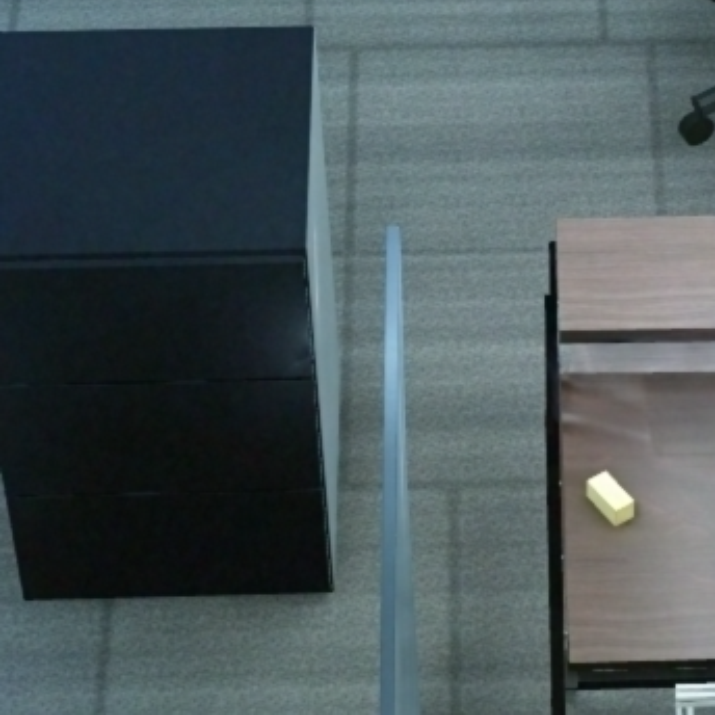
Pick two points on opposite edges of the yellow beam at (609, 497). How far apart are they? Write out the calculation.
Real span ≈ 6.8 cm
Opposite edges: (592, 478), (629, 519)
Apparent span = √((629 − 592)² + (519 − 478)²) = 55 px
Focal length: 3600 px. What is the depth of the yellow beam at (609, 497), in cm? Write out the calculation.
Depth = focal length × real span / apparent span = 3600 × 6.8 / 55 = 445.1 cm
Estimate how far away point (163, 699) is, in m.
5.089
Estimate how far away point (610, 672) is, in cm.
499.3
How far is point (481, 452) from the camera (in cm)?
542.9
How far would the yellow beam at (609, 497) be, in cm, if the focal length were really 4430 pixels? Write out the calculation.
Depth = focal length × real span / apparent span = 4430 × 6.8 / 55 = 547.7 cm
